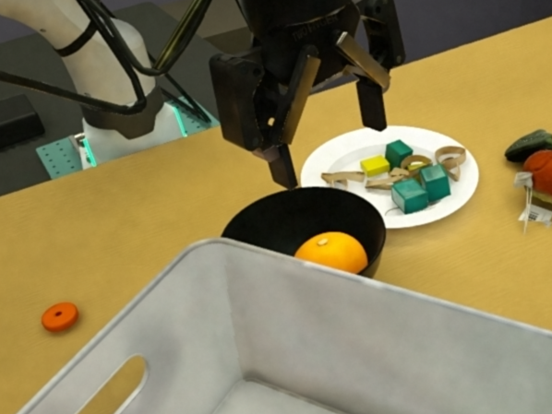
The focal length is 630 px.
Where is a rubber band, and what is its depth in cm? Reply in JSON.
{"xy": [397, 171], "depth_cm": 80.3}
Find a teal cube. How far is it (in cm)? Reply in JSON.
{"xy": [407, 194], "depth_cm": 75.3}
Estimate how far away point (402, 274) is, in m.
0.683
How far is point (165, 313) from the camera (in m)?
0.478
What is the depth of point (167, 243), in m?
0.757
